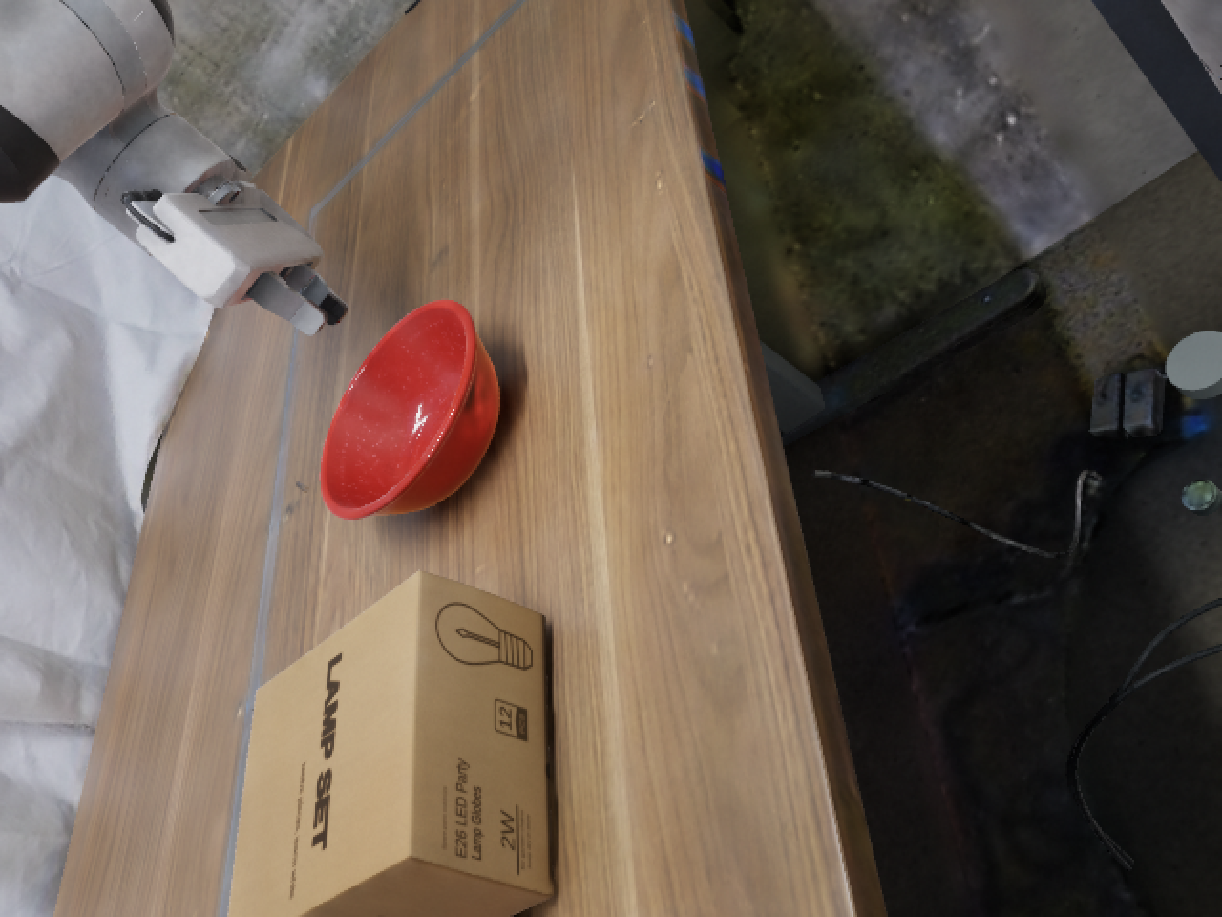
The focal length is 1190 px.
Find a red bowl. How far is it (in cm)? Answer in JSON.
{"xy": [377, 430], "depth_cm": 86.0}
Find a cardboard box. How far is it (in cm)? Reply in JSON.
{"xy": [421, 725], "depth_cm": 55.8}
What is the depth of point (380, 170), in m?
1.173
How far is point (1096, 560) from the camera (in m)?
1.407
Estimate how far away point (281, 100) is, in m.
1.421
